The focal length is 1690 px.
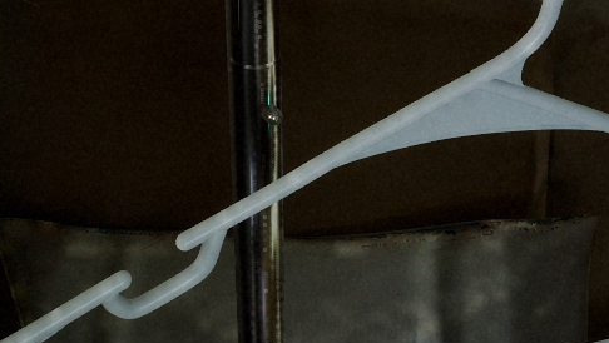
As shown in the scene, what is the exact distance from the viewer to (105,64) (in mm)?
1874

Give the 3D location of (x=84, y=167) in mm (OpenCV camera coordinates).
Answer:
(-243, -5, 1885)

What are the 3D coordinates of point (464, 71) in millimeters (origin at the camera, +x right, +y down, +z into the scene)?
(178, -111, 1873)

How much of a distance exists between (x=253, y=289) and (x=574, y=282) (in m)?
1.01

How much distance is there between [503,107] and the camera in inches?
22.37

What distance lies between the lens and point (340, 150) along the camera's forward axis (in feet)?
1.81

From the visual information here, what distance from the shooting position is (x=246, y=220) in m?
0.80

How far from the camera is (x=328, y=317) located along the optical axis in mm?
1796

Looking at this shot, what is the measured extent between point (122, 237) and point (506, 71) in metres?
1.34

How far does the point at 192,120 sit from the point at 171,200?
0.09 m

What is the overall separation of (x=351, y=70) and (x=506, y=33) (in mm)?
184

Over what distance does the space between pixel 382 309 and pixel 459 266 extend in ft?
0.31

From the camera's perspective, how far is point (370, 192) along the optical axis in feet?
6.13

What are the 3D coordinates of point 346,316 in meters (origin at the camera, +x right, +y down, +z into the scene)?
(0.045, 0.153, 1.792)

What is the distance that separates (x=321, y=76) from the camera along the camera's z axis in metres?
1.87

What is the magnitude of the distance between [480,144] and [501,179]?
0.05 meters

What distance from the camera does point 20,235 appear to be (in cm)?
187.9

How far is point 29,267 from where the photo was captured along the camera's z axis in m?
1.87
